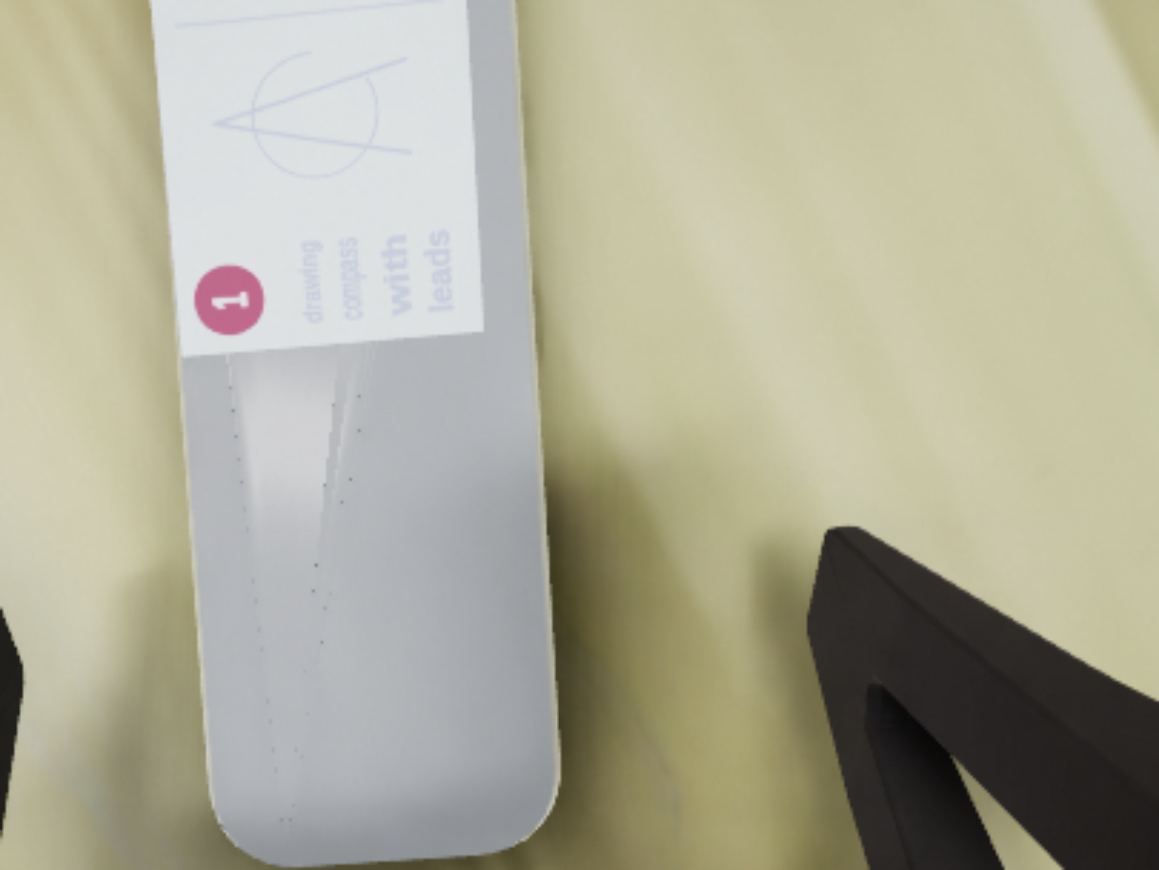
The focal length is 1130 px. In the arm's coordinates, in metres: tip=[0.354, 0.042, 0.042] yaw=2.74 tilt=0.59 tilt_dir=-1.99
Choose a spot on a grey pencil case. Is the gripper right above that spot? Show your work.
Grey pencil case: at (410, 436)
Spot straight below the gripper: (412, 562)
Error right in the picture ≈ 0.000 m
Error up in the picture ≈ 0.015 m
Picture right, in the arm's axes = (cos(yaw), sin(yaw)) = (cos(2.74), sin(2.74)) = (-0.920, 0.391)
Picture up, in the arm's axes = (-sin(yaw), cos(yaw)) = (-0.391, -0.920)
Move = error right × picture right + error up × picture up = 0.000 × (-0.920, 0.391) + 0.015 × (-0.391, -0.920) = (-0.006, -0.014) m
Target = tip + move = (0.354, 0.042) + (-0.006, -0.014) = (0.348, 0.028) m
Length of the move = √((-0.006)² + (-0.014)²) = 0.015 m
Lined up (within 0.02 m)? 0.015 < 0.02, so yes
